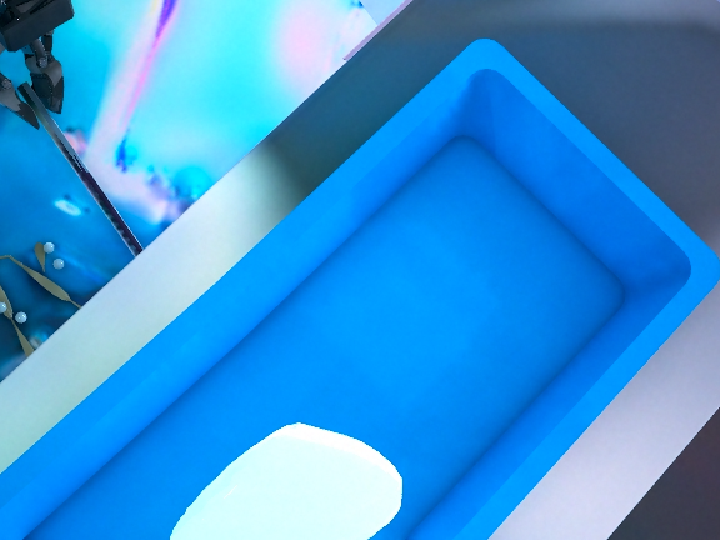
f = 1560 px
For the log: distance between the spot at 698,536 and the long thin stick at 91,189?
[1] 1.74 metres [2] 0.67 metres [3] 1.08 metres [4] 0.42 metres
2
How far off is the spot at 73,155 from whoever took this picture?
[1] 1.45 metres [2] 2.44 metres [3] 6.92 metres [4] 4.11 metres
1
What depth would a depth sensor at the camera report for the long thin stick at 91,189?
[1] 1.45 metres [2] 2.03 metres
1
From where this photo was taken, how far away is the spot at 550,134?
[1] 1.01 metres [2] 2.01 metres
1
